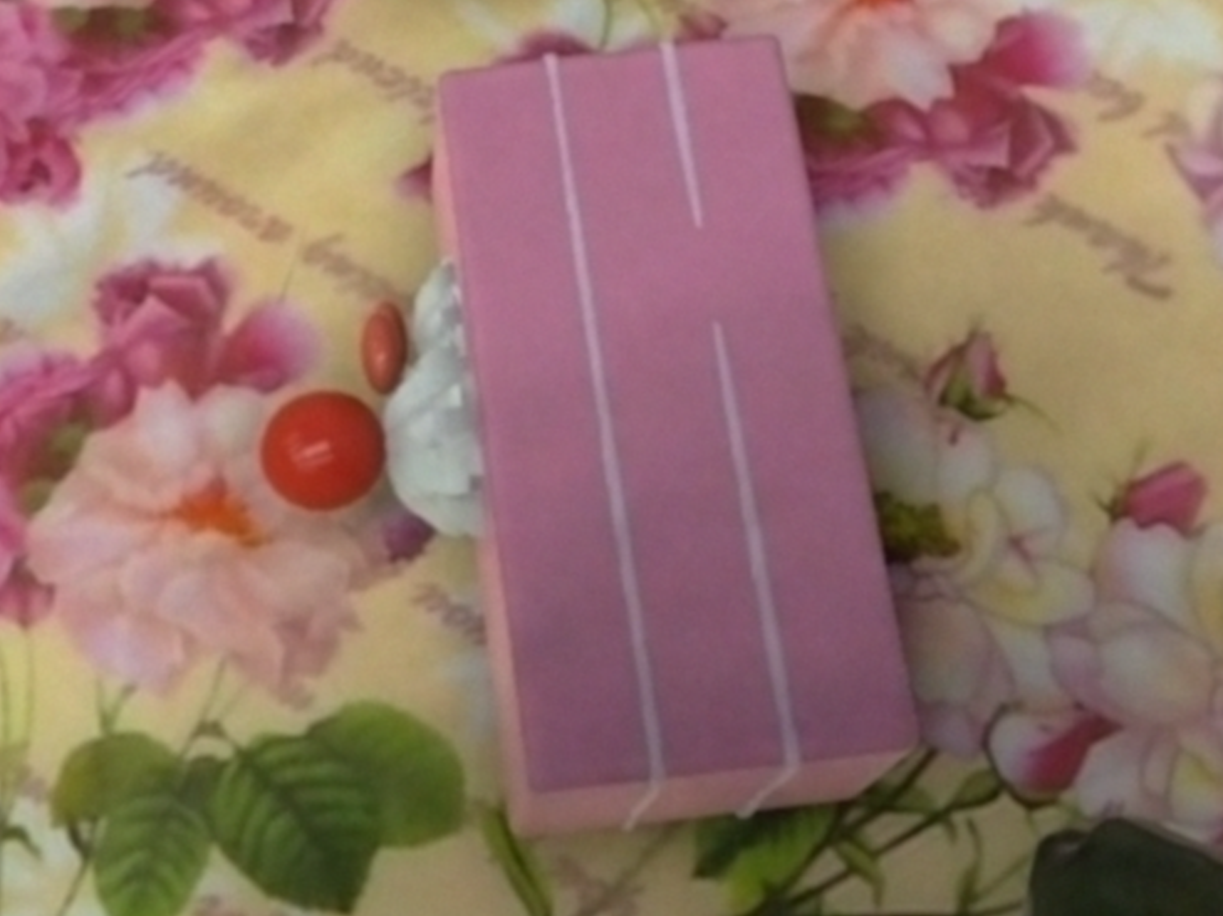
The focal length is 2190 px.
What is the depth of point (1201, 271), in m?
0.219
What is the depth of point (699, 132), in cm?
19.6
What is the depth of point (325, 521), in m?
0.212
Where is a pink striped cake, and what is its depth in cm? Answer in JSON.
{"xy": [568, 394], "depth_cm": 18.7}
